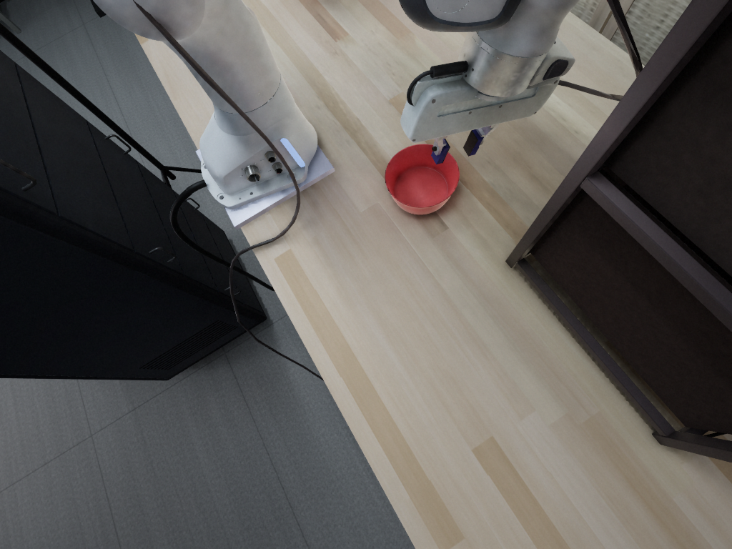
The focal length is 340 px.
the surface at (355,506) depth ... 113.0 cm
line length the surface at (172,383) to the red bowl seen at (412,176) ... 128.7 cm
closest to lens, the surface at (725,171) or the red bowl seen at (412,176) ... The surface at (725,171)
